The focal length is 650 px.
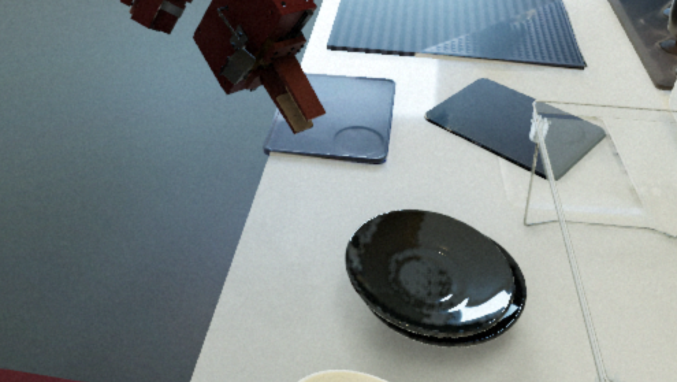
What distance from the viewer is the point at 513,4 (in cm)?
112.3

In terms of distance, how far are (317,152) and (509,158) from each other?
229 millimetres

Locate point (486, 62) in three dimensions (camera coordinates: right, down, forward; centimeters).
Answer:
(22.0, -19.2, 97.1)

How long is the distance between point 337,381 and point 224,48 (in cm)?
35.9

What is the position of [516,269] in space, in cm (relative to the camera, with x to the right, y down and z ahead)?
(16.5, 7.2, 60.4)

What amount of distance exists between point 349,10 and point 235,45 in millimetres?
494

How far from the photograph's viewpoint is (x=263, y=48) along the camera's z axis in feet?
2.005

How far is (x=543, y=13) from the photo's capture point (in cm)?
110.0

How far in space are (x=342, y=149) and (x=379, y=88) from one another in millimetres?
156

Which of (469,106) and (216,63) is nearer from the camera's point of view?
(216,63)

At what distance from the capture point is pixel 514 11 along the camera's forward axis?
1.101 m

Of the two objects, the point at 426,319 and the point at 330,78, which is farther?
the point at 330,78

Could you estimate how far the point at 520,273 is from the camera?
59.9cm

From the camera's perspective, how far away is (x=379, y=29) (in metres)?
1.032

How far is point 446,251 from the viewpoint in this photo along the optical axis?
0.621m

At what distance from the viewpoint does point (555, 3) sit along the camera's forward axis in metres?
1.133

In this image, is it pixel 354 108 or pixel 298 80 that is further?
pixel 354 108

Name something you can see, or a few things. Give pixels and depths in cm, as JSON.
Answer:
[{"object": "black saucer", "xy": [441, 275], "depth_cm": 59.9}]
